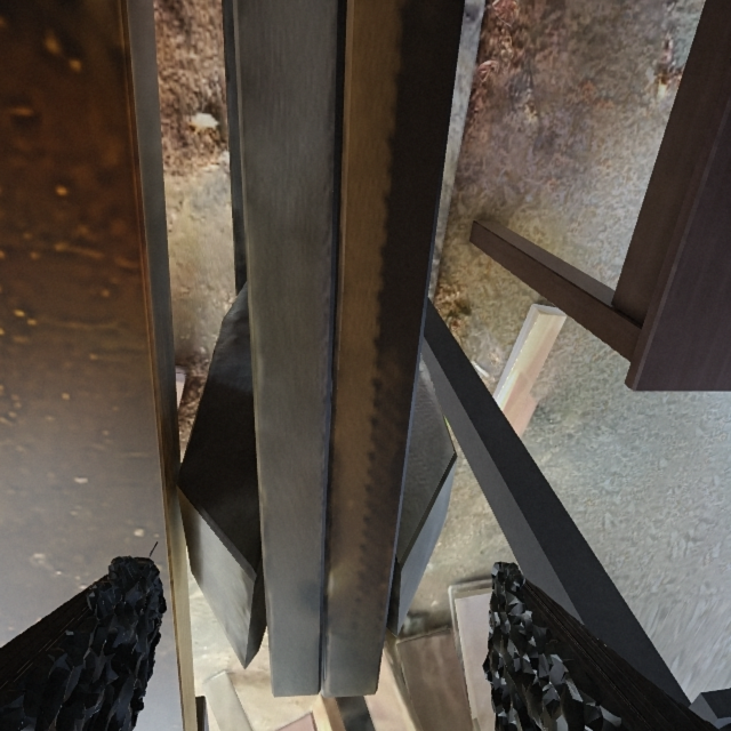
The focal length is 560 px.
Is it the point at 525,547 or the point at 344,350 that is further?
the point at 525,547

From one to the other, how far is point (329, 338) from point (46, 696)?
0.074 m

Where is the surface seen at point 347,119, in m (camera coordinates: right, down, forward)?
(-0.003, -0.043, 0.097)

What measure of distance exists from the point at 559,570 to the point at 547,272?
0.437 meters

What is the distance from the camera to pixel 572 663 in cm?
6.5

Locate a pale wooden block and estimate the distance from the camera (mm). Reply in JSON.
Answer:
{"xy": [519, 370], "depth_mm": 1126}

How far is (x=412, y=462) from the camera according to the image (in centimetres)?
19.1

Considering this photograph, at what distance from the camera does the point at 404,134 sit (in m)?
0.099

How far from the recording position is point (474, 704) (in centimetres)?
139.1

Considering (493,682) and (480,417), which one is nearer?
(493,682)

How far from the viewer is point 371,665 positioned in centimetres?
16.7

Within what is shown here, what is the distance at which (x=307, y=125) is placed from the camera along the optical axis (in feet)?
0.317

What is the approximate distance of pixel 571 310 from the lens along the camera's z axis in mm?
691

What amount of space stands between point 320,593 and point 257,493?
37mm

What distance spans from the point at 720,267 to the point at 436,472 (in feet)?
1.524

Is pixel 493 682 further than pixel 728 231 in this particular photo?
No

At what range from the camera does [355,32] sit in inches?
3.59

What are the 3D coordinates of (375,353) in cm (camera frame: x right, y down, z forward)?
(0.2, -0.3, 11.9)
